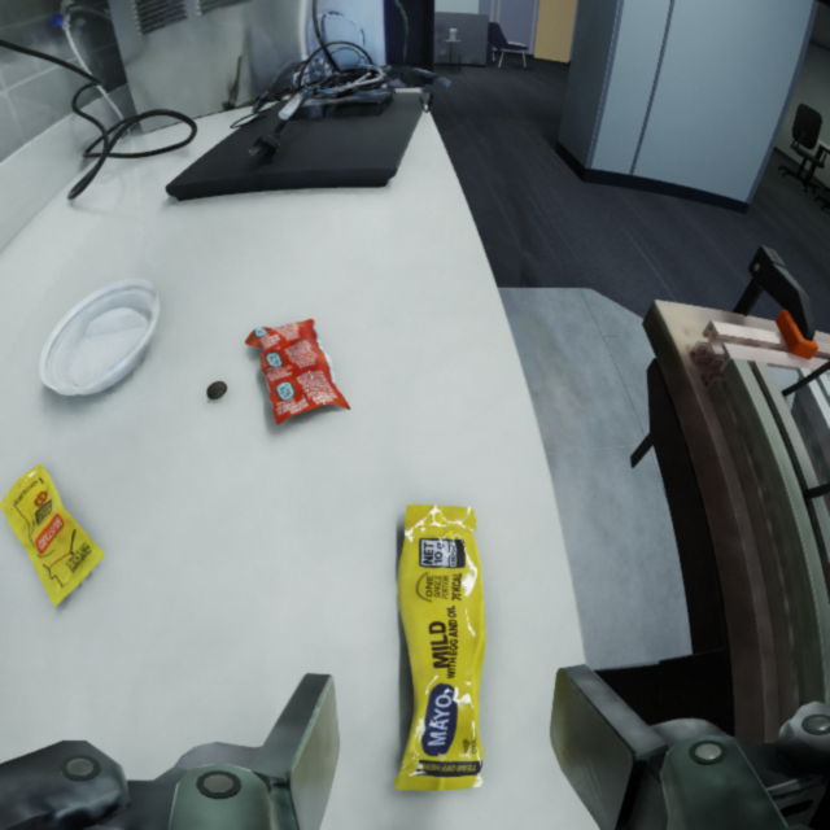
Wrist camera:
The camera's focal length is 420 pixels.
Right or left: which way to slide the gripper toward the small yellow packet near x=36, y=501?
Left
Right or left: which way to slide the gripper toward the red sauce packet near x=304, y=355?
Left
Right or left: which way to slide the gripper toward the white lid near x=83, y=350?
Left
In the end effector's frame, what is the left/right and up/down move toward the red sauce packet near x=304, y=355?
61 mm left / 110 mm up
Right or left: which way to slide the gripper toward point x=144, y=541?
Left
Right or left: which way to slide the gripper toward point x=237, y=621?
Left
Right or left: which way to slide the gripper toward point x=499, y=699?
Right
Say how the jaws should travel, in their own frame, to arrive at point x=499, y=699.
22 mm right / 27 mm down / 48 mm forward
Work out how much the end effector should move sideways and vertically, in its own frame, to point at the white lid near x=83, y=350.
225 mm left / 126 mm up
